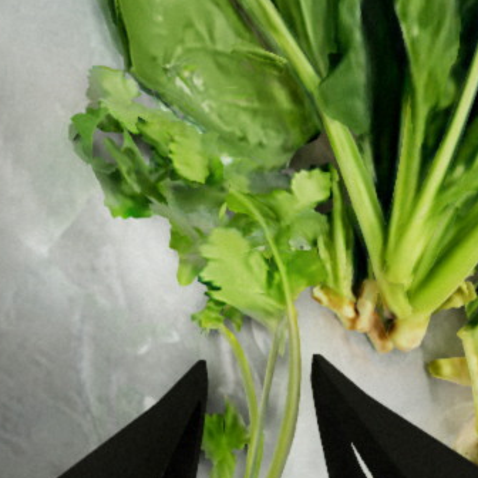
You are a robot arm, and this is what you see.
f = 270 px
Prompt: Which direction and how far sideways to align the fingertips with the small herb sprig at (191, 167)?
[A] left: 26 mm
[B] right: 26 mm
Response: A

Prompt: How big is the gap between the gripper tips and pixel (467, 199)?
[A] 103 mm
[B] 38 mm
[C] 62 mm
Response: A

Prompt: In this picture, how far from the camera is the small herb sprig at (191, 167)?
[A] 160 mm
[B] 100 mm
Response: B

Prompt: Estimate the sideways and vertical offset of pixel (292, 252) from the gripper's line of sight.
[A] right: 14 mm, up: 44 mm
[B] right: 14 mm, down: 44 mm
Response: A

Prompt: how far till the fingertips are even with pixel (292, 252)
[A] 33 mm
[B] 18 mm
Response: B

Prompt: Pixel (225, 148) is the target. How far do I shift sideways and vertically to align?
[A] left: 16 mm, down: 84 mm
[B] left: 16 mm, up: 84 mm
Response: B

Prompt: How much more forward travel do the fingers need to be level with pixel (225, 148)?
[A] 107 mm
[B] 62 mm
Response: B

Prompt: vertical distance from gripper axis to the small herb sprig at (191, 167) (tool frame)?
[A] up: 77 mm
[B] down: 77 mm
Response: A

